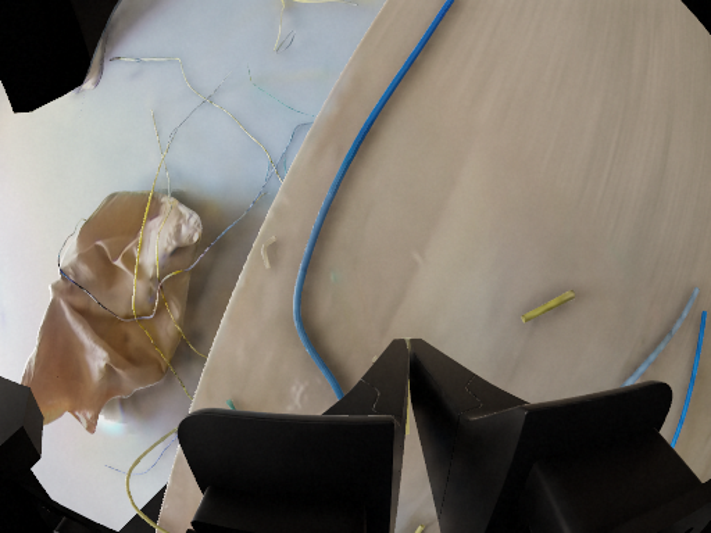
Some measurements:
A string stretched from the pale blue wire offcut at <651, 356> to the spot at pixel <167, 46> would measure 1.01m.
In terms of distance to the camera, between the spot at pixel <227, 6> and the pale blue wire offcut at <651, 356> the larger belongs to the spot at pixel <227, 6>.
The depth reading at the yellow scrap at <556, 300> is 0.14m.
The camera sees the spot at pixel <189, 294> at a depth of 0.66m.
